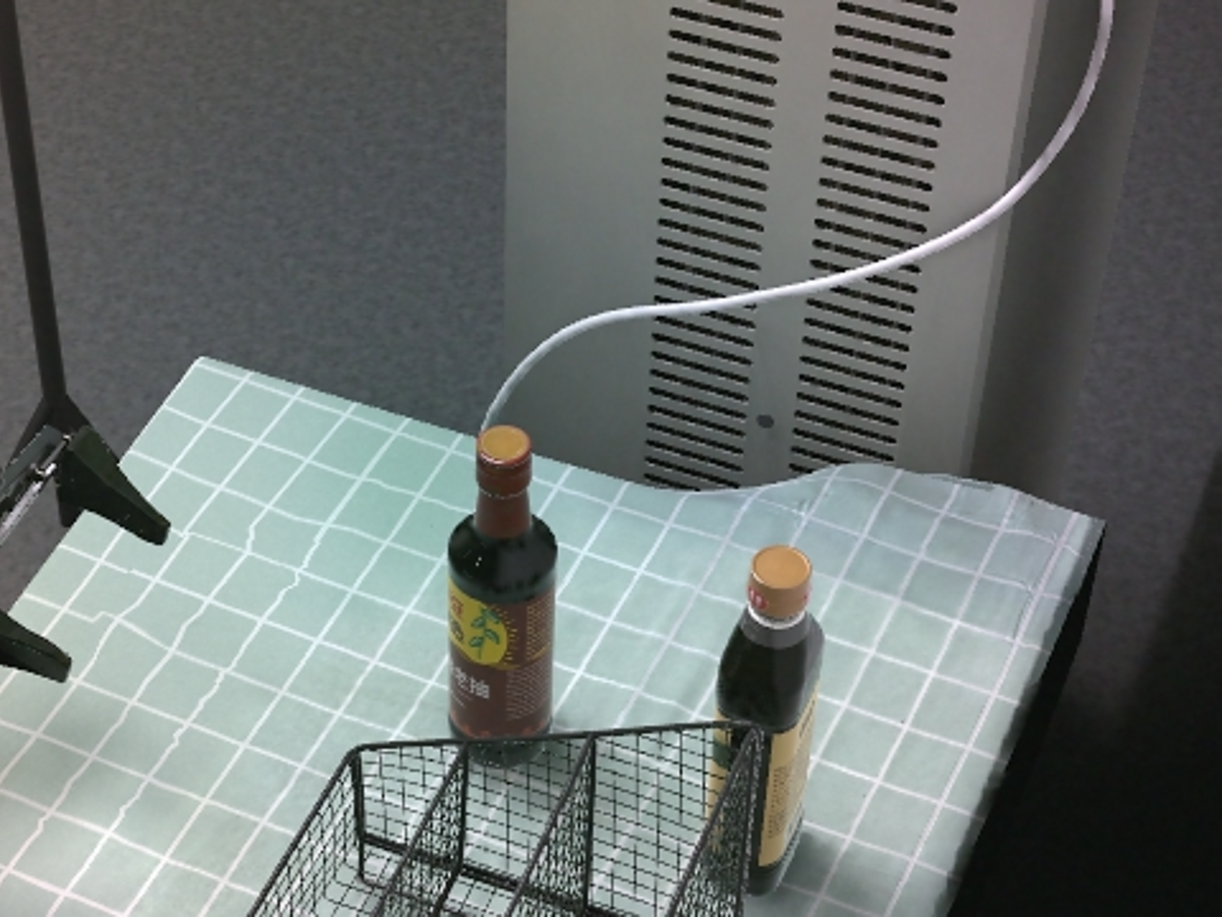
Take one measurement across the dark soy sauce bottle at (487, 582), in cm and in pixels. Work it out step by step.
Real span: about 6.2 cm
Endpoints: (448, 582), (557, 582)
Span in pixels = 557 - 448 = 109 px
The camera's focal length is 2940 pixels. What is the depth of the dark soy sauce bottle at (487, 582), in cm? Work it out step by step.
Depth = focal length * real span / span in pixels = 2940 * 6.2 / 109 = 167.2 cm
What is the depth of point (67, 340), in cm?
315.6
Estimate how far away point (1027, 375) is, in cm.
217.5
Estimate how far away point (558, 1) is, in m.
1.848
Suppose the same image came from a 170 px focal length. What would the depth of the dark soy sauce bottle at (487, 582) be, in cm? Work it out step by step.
Depth = focal length * real span / span in pixels = 170 * 6.2 / 109 = 9.7 cm
